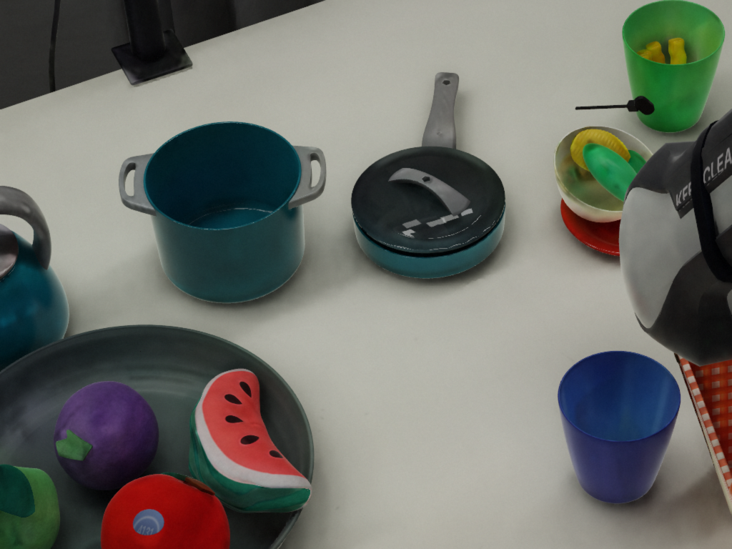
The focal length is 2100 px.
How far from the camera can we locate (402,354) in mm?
1480

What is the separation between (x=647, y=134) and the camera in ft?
5.336

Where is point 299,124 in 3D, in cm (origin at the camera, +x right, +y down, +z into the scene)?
(-5.2, -11.8, 165.7)

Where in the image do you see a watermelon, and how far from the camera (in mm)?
[224,407], 1388 mm

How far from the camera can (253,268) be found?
1495mm

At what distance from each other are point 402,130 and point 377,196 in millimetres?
119

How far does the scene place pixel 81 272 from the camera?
155.4 cm

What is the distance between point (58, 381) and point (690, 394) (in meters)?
0.435

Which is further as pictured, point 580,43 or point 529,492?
point 580,43

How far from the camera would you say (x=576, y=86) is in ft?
5.480

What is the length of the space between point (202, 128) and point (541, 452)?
35.1cm

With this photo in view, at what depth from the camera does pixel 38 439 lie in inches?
56.49

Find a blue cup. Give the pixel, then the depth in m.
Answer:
(595,395), 1.384 m

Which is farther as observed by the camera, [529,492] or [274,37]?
[274,37]

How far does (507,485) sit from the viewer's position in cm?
139.3

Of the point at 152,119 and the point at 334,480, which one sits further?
the point at 152,119

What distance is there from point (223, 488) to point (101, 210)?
0.333 metres

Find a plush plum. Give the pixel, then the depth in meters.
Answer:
(102, 457), 1.357 meters

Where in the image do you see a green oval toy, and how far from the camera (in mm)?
(597, 159), 1519 mm

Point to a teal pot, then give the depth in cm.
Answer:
[254, 203], 158.8 cm

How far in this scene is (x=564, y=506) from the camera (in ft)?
4.523

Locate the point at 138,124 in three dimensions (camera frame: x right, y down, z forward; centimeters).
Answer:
(-18.0, -11.9, 166.7)
